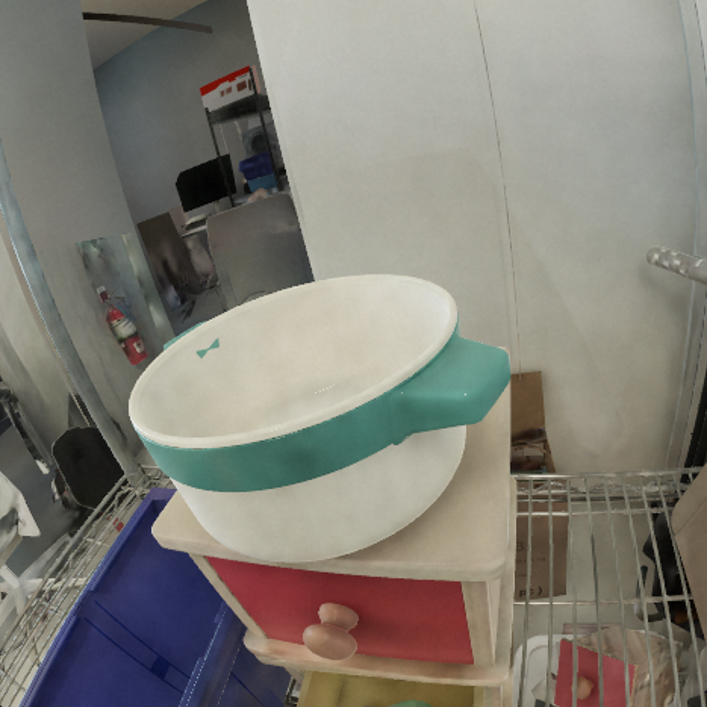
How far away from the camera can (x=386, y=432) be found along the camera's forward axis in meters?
0.12

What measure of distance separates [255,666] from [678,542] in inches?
14.29

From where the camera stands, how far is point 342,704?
0.26m

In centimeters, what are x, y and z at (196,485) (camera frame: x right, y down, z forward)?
(-4.7, 3.8, 12.5)

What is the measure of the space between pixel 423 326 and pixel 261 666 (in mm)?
248

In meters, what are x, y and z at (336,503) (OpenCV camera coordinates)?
(-0.005, 0.043, 0.125)

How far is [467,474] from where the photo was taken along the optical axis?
163 millimetres

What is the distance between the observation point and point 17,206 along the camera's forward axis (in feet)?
1.49

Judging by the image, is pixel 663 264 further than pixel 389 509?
Yes

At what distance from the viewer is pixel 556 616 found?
901 mm

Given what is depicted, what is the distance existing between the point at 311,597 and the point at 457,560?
8.2 cm

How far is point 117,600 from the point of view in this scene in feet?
0.91

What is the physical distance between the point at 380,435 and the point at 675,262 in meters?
0.80

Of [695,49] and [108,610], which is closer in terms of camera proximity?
[108,610]

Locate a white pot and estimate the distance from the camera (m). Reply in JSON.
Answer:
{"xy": [227, 417], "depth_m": 0.219}

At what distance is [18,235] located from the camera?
1.515 ft

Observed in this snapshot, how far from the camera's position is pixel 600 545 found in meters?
1.04
